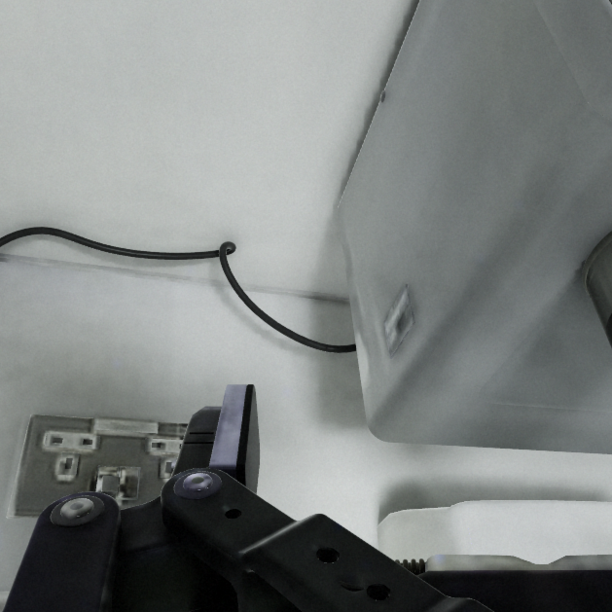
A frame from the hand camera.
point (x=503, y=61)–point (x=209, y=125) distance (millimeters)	271
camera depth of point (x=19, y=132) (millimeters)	524
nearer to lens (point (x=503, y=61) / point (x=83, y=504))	point (x=83, y=504)
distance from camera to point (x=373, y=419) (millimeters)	445
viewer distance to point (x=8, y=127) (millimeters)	520
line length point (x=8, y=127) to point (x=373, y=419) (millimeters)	357
